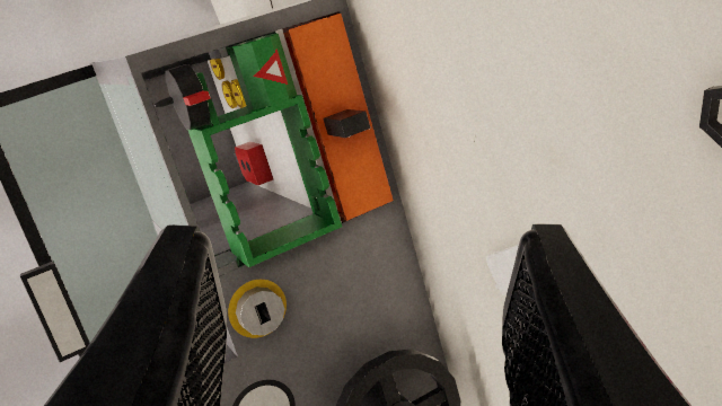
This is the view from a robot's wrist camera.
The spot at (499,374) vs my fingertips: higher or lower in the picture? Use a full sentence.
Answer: In the picture, the spot at (499,374) appears lower than the fingertips.
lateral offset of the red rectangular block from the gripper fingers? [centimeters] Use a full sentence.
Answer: With respect to the gripper tips, the lateral displacement of the red rectangular block is 6.9 centimetres to the left.
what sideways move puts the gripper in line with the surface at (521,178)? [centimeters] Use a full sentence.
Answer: Laterally, the surface at (521,178) lies away from the gripper tips by 7.0 centimetres to the right.
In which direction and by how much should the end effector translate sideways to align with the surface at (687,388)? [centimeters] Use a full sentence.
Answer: Measured left/right from the fingertips, the surface at (687,388) sits 12.4 centimetres to the right.
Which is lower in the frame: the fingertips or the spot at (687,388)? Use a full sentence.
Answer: In the frame, the spot at (687,388) appears lower than the fingertips.
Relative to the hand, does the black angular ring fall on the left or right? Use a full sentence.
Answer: Relative to the end effector, the black angular ring falls on the right.
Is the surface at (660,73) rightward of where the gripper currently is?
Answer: Yep.
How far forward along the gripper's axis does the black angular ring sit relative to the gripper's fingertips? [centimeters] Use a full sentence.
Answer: The black angular ring lies ahead of the gripper tips, along the gripper axis, by 9.1 centimetres.
